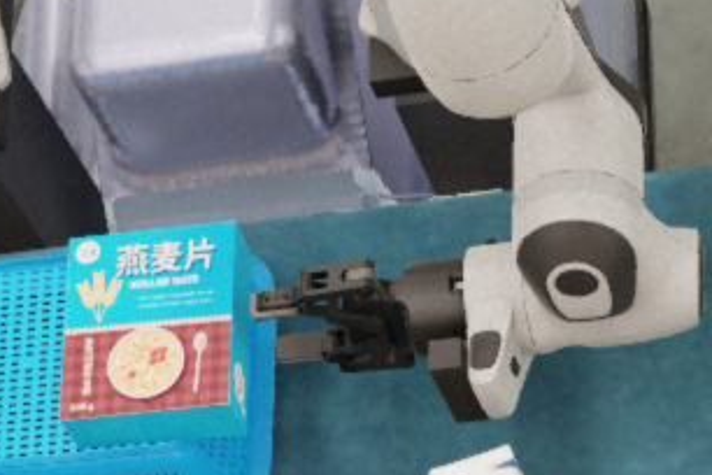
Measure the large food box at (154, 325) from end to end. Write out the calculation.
Actual size ≈ 17.2 cm
Edge pixels: (154, 228), (154, 442)
Apparent size = 442 - 228 = 214 px
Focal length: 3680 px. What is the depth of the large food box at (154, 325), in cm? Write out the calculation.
Depth = focal length × actual size / apparent size = 3680 × 17.2 / 214 = 295.8 cm
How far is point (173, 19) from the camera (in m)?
3.164
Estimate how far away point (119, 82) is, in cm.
317.8
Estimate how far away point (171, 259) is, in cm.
290.6
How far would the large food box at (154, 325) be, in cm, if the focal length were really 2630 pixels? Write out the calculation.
Depth = focal length × actual size / apparent size = 2630 × 17.2 / 214 = 211.4 cm
